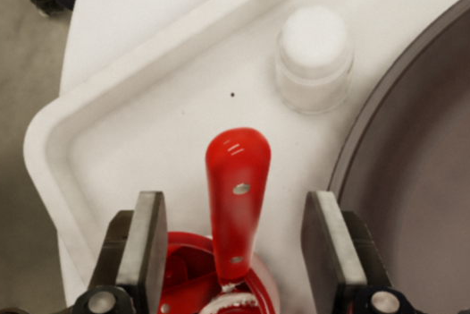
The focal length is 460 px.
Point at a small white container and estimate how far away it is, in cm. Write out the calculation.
Position in the image: (319, 50)
Opposite edges: (275, 59), (353, 59)
Apparent span = 353 − 275 = 78 px
Actual span ≈ 3.7 cm
Distance = focal length × actual span ÷ apparent span = 460 × 3.7 ÷ 78 = 21.8 cm
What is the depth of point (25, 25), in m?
1.160
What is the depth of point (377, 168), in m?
0.241
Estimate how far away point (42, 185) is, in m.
0.272
